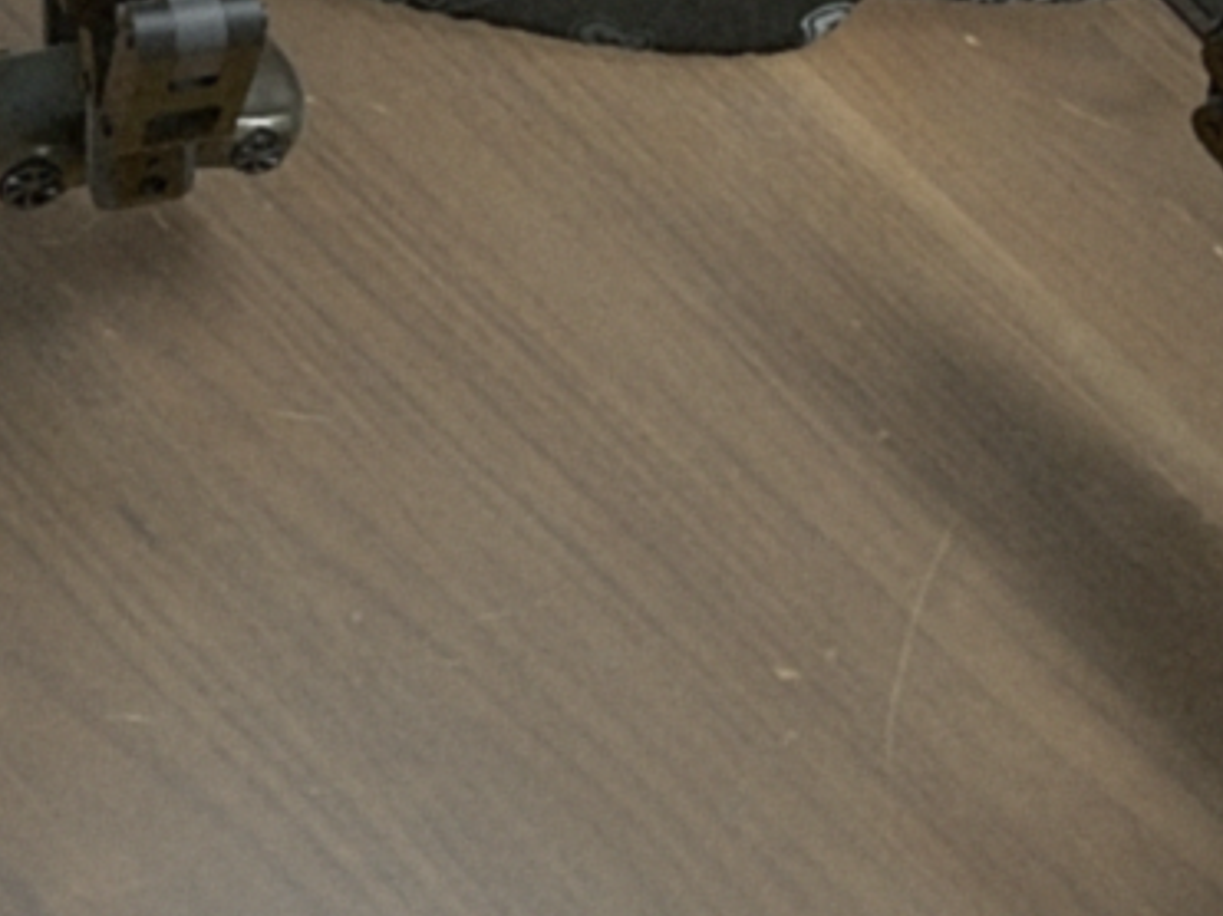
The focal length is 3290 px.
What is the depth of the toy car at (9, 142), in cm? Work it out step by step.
Actual size ≈ 3.5 cm
Edges: (4, 49), (14, 207)
Size in the image = √((14 − 4)² + (207 − 49)²) = 158 px
Depth = focal length × actual size ÷ size in the image = 3290 × 3.5 ÷ 158 = 72.9 cm
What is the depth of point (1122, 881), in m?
0.73
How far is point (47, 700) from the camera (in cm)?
69.9
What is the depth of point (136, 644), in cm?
71.2
